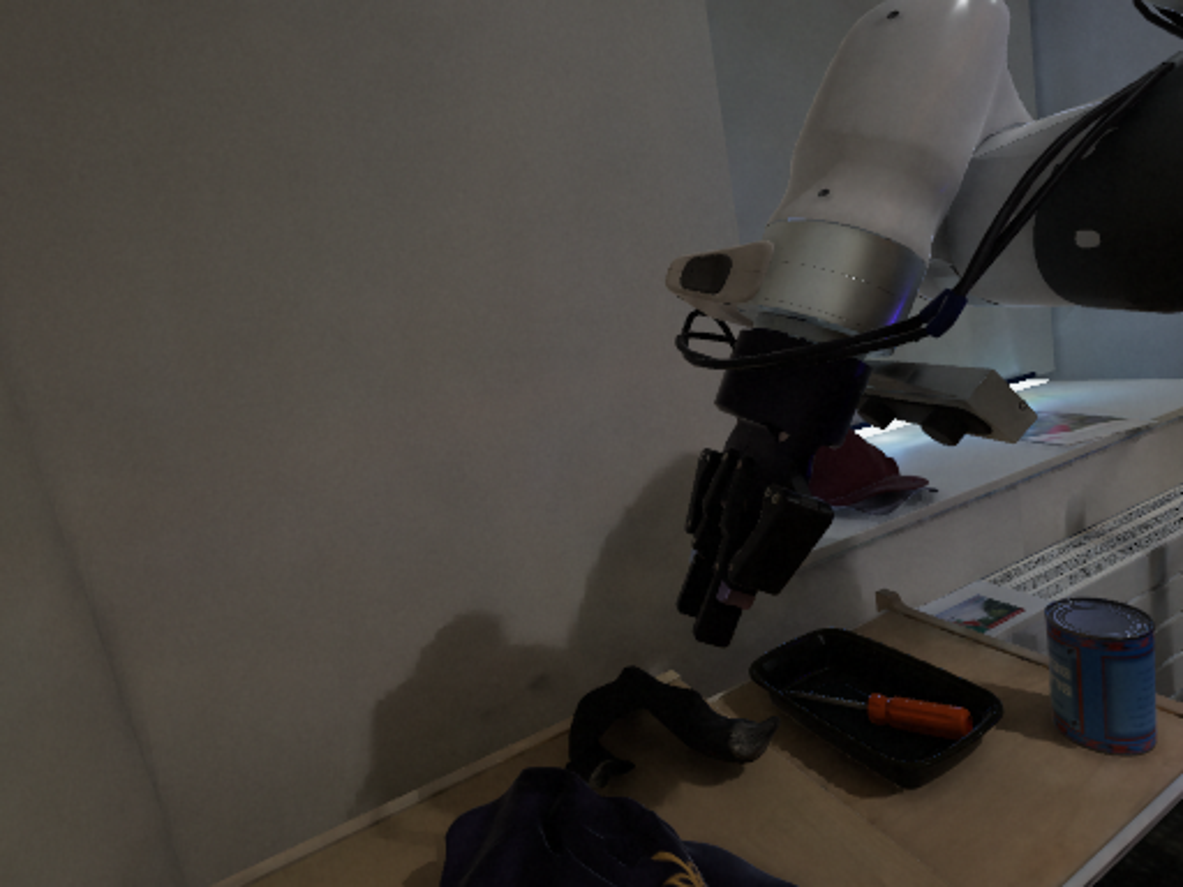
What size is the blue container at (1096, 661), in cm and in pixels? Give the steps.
True size ~ 13.3 cm
Opposite edges: (1099, 598), (1102, 752)
Size in pixels = sqrt((1102 - 1099)**2 + (752 - 598)**2) = 154 px
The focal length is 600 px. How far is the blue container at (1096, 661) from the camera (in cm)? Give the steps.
Depth = focal length * true size / size in pixels = 600 * 13.3 / 154 = 51.8 cm
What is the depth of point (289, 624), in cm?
62.8
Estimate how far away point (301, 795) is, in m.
0.646
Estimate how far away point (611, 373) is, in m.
0.745
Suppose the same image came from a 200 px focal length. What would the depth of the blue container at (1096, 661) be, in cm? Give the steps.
Depth = focal length * true size / size in pixels = 200 * 13.3 / 154 = 17.3 cm
